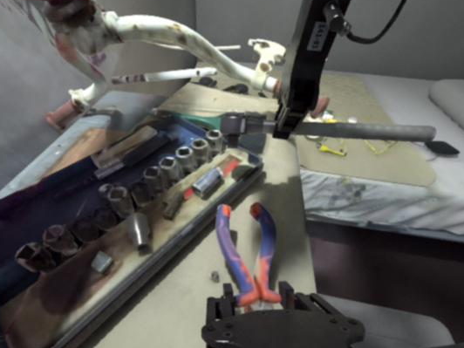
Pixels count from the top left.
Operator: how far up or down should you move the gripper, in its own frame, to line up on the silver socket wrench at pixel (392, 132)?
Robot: The up/down offset of the silver socket wrench at pixel (392, 132) from the tool axis, in the gripper's own frame, is 15.1 centimeters up.
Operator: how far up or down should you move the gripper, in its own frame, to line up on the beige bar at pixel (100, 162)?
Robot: The up/down offset of the beige bar from the tool axis, in the gripper's own frame, is 13.2 centimeters up.
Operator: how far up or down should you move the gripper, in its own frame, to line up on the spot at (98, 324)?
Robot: The up/down offset of the spot at (98, 324) from the tool axis, in the gripper's own frame, is 3.1 centimeters down.
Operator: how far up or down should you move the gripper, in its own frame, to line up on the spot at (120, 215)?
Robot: The up/down offset of the spot at (120, 215) from the tool axis, in the gripper's own frame, is 6.0 centimeters up.
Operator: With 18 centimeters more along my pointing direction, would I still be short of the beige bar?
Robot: No
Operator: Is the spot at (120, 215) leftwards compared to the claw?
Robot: Yes
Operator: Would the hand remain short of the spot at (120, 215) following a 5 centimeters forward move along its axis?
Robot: Yes
